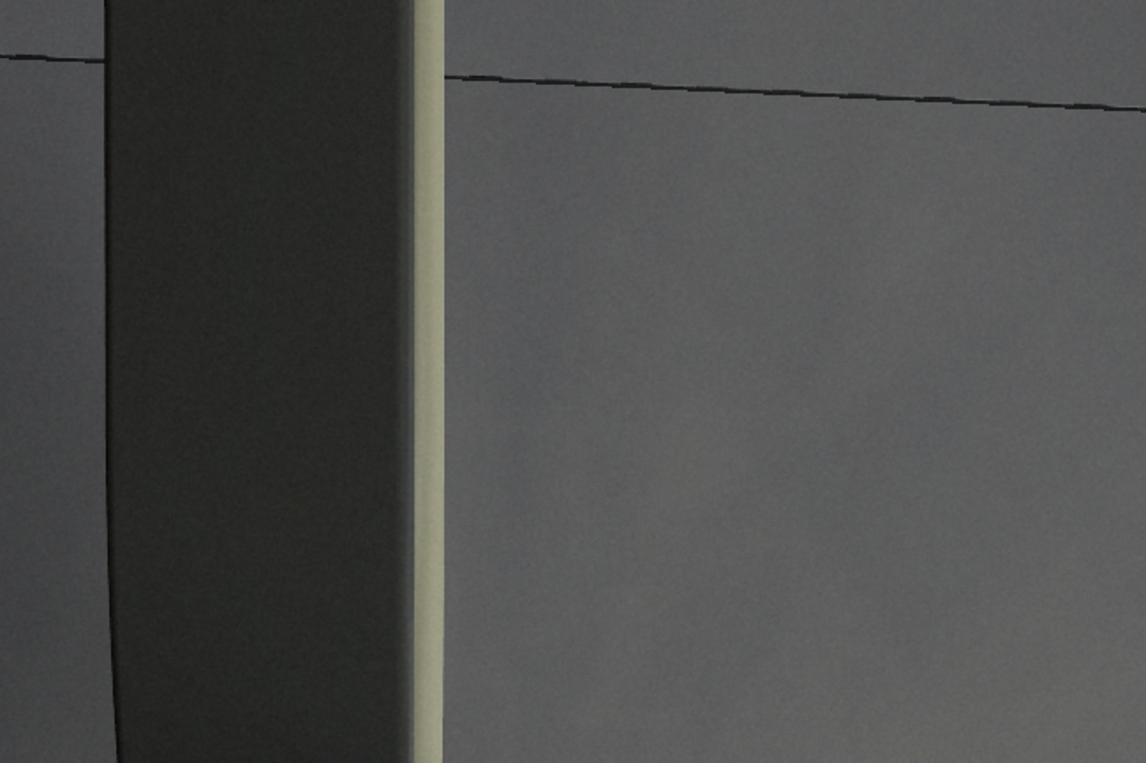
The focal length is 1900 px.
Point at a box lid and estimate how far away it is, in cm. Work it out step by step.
Position in the image: (237, 501)
Endpoints: (107, 518), (444, 518)
Size in pixels = 444 - 107 = 337 px
Actual size ≈ 1.7 cm
Distance from the camera = focal length * actual size / size in pixels = 1900 * 1.7 / 337 = 9.6 cm
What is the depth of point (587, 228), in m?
0.64
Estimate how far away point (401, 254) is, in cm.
9.1
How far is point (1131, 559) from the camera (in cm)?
55.5
